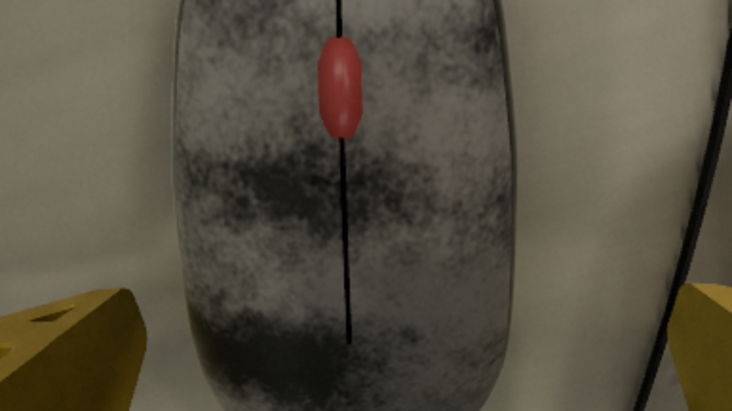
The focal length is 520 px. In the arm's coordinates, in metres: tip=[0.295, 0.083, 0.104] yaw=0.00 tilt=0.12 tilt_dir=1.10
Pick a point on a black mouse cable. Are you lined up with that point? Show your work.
Black mouse cable: at (700, 206)
Going straight down, the gripper lands at: (399, 233)
Gap right in the image ≈ 0.065 m
Gap up in the image ≈ 0.005 m
Image right, in the arm's axes = (cos(yaw), sin(yaw)) = (cos(0.00), sin(0.00)) = (1.000, 0.000)
Image up, in the arm's axes = (-sin(yaw), cos(yaw)) = (0.000, 1.000)
Move = gap right · image right + gap up · image up = 0.065 · (1.000, 0.000) + 0.005 · (0.000, 1.000) = (0.065, 0.005) m
Target = tip + move = (0.295, 0.083) + (0.065, 0.005) = (0.360, 0.088) m
Distance to move = √(0.065² + 0.005²) = 0.065 m
Lined up (within 0.02 m)? 0.065 ≥ 0.02, so no
